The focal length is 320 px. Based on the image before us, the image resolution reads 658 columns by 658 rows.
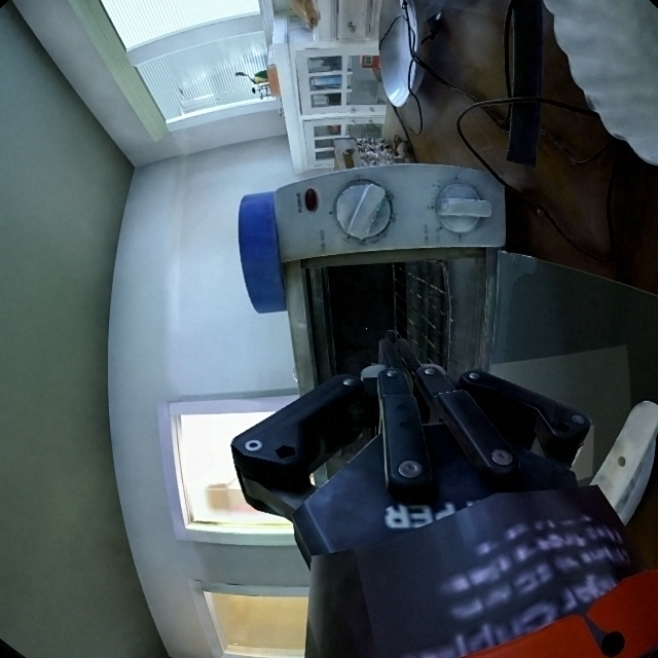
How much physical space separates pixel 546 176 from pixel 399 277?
299 mm

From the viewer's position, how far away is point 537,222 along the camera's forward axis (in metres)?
0.203

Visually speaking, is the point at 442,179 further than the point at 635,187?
Yes

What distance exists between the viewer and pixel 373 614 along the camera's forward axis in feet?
0.107

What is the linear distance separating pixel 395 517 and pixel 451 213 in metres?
0.195

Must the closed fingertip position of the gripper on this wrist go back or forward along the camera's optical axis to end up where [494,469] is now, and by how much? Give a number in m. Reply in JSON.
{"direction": "back", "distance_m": 0.104}

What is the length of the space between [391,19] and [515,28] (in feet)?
1.390

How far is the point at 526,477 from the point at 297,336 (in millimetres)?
198

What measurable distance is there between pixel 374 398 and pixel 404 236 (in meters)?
0.140

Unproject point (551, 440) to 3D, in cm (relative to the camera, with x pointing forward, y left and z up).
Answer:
(8.2, -7.4, -3.7)

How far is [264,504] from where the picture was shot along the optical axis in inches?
3.48

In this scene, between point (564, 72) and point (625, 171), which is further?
point (564, 72)

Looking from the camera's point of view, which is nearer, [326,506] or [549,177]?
[326,506]

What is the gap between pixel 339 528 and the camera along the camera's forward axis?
0.204ft

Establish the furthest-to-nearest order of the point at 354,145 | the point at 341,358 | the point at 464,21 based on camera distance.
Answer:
the point at 354,145 → the point at 341,358 → the point at 464,21

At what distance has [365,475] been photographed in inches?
3.11

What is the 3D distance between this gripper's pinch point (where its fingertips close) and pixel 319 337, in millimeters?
191

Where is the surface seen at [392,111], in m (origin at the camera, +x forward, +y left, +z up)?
(0.528, -0.128, 0.440)

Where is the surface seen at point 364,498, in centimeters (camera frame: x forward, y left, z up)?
(7.1, -0.9, -4.2)

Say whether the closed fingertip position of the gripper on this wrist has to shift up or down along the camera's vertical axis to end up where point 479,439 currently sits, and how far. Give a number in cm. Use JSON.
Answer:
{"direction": "down", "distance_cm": 1.7}

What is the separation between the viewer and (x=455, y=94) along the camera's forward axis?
0.273m

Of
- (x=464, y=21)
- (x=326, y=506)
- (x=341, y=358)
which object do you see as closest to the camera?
(x=326, y=506)

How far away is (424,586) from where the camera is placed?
0.034 meters

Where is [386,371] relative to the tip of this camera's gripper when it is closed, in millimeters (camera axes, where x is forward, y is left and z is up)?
(-44, 11, -3)

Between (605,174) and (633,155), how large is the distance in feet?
0.087

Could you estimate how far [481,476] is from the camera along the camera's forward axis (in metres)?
0.072

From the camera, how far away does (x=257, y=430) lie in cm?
9.4
